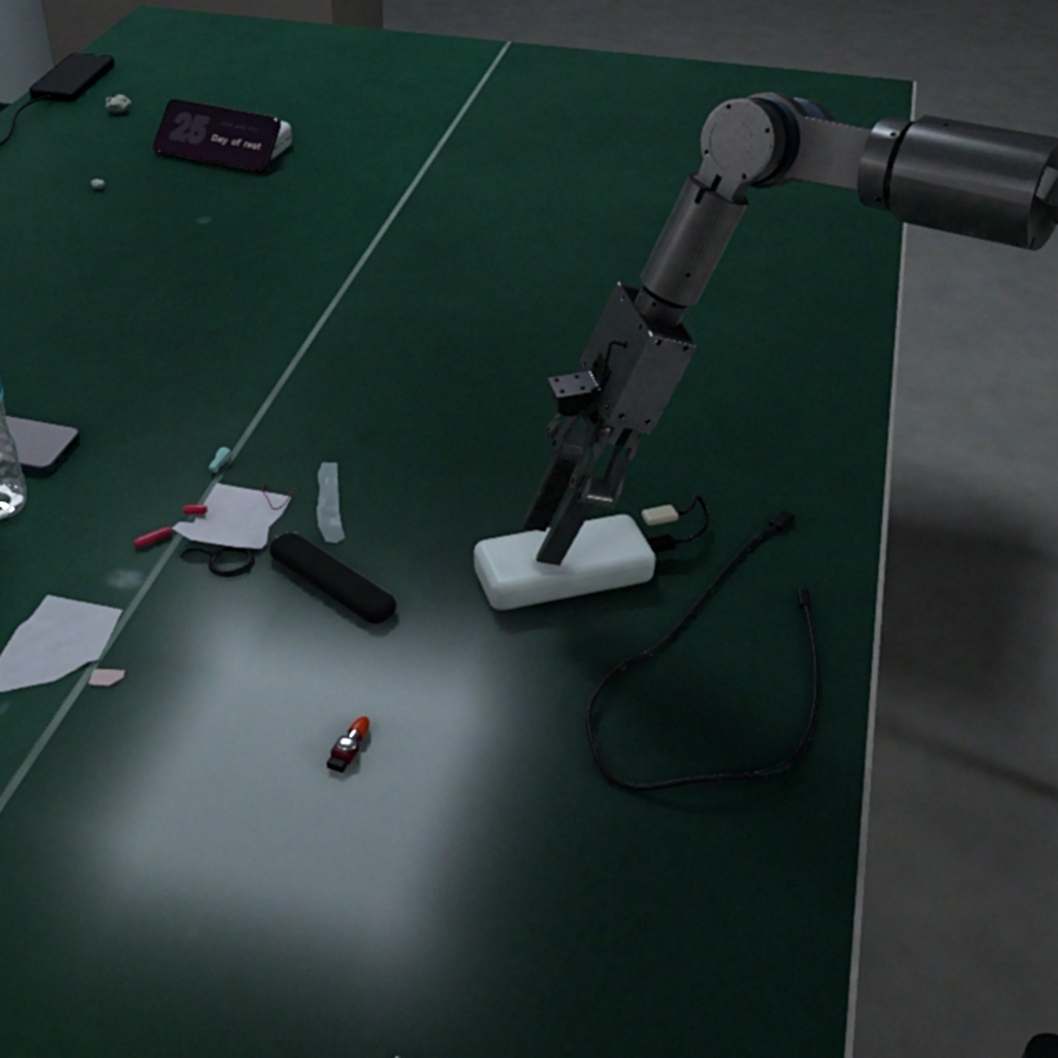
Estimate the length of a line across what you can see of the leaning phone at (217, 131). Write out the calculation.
Actual size ≈ 8.1 cm
Endpoints: (211, 165), (222, 107)
Size in pixels = √((222 - 211)² + (165 - 107)²) = 59 px
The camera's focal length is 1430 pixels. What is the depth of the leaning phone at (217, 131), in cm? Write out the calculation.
Depth = focal length · actual size / size in pixels = 1430 · 8.1 / 59 = 196.3 cm
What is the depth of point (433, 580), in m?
1.24
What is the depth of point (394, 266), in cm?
167.5
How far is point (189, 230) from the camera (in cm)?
174.4
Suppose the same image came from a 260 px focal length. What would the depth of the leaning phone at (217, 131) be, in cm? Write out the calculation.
Depth = focal length · actual size / size in pixels = 260 · 8.1 / 59 = 35.7 cm
